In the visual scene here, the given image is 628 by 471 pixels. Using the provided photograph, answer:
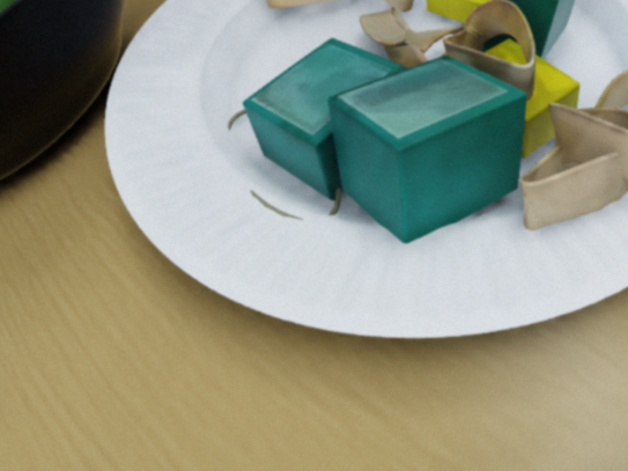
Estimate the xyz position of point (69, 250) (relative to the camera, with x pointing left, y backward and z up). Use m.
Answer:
(0.082, -0.154, -0.007)

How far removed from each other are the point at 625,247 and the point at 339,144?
0.071 m

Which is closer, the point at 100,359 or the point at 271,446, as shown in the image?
the point at 271,446

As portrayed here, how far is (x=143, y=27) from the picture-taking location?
7.18 inches

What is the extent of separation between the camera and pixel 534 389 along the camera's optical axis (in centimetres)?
9.9

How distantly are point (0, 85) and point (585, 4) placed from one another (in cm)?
21.9

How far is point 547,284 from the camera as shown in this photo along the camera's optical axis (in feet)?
0.305

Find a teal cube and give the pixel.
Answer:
(397, 144)

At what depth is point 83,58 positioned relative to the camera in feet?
0.542

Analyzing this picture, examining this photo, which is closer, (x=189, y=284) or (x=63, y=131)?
(x=189, y=284)

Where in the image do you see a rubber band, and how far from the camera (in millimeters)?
(619,155), 95 millimeters

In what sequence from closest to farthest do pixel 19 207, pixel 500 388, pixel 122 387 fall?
pixel 500 388 < pixel 122 387 < pixel 19 207

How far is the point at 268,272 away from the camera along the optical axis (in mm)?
111

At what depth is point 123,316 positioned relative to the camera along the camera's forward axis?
0.134m

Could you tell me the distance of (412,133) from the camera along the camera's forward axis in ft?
0.318

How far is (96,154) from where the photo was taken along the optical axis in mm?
180

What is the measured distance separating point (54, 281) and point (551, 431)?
146mm

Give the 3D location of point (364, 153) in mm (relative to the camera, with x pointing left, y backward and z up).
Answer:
(-11, -109, 18)

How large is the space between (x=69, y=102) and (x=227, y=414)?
0.134 m

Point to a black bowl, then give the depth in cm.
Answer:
(22, 107), 15.0 cm
